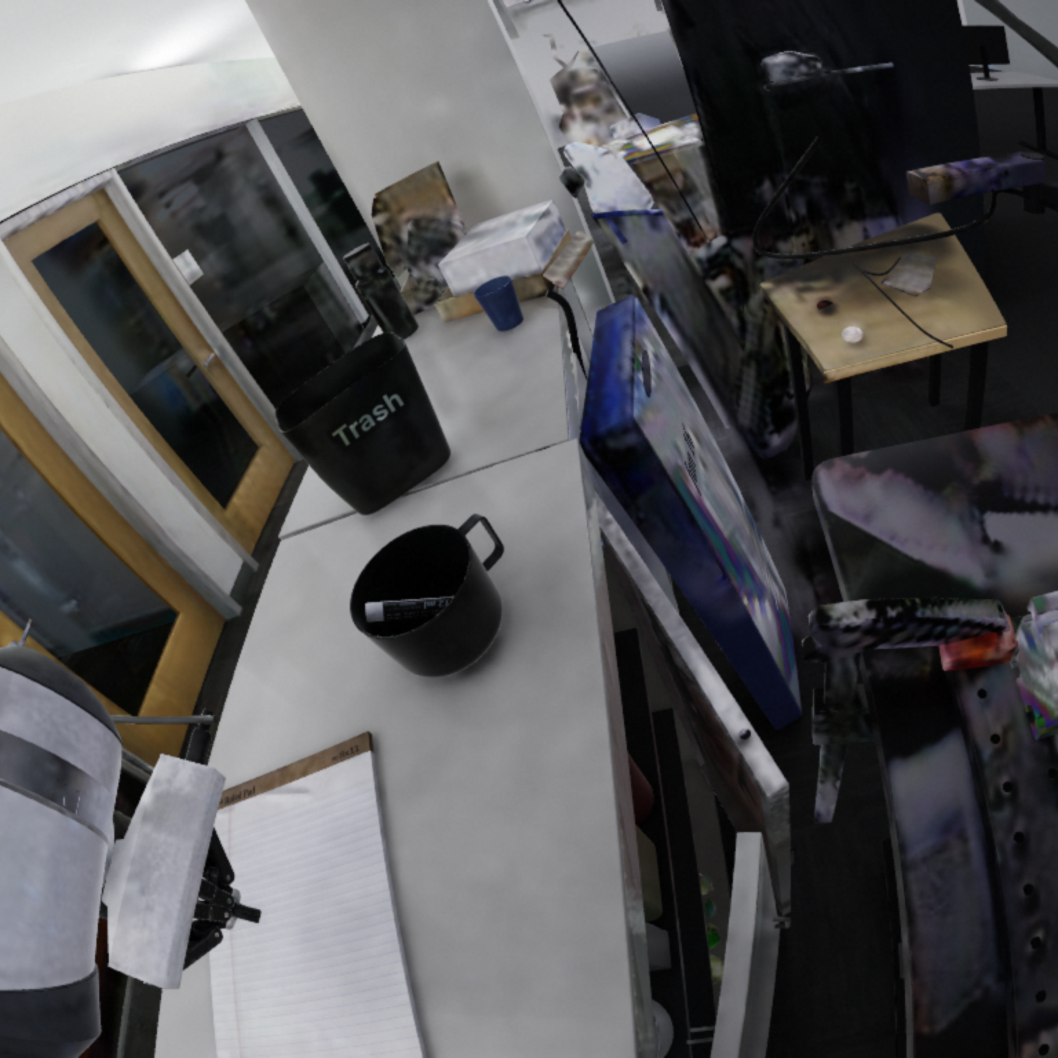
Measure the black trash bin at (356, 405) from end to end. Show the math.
Actual size ≈ 17.1 cm
Edge pixels: (311, 467), (425, 389)
Apparent size = sqrt((425 - 311)^2 + (467 - 389)^2) = 138 px
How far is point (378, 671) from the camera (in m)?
0.569
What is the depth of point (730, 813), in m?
1.196
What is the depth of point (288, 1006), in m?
0.336
